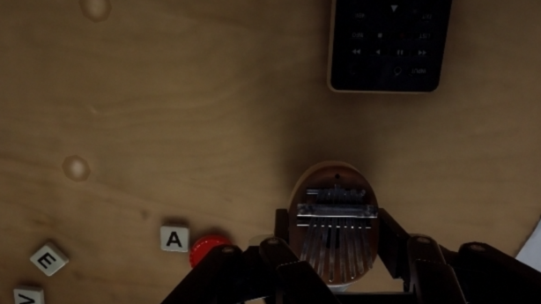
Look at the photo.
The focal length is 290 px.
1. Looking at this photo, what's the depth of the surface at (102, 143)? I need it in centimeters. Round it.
~18 centimeters
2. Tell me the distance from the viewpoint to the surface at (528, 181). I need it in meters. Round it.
~0.18 meters
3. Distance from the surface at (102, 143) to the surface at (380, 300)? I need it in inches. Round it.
~7 inches
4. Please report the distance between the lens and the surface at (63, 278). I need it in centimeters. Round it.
~20 centimeters
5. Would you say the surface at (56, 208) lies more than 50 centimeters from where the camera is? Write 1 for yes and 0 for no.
0
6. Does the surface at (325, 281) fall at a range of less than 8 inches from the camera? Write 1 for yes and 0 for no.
1
